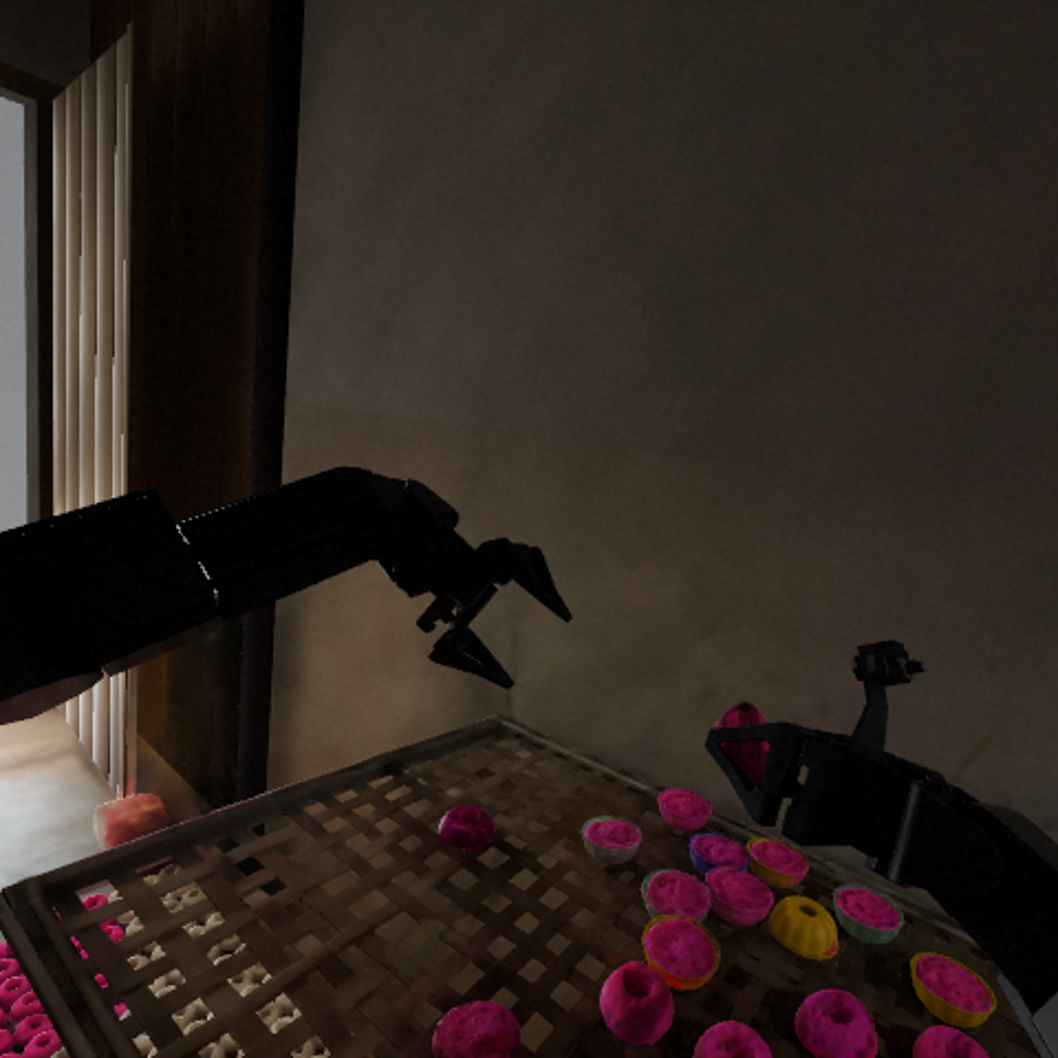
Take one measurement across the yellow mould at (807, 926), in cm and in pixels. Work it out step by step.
True span ≈ 5.8 cm
Opposite edges: (769, 926), (834, 926)
Span in the image = 834 - 769 = 65 px
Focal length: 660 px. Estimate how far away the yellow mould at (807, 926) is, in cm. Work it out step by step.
Distance = focal length · true span / span in the image = 660 · 5.8 / 65 = 58.9 cm
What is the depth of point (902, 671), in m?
0.430
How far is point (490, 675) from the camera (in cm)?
60.8
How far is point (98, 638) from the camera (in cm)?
43.0
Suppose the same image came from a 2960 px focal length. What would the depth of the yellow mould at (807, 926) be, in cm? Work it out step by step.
Distance = focal length · true span / span in the image = 2960 · 5.8 / 65 = 264.1 cm
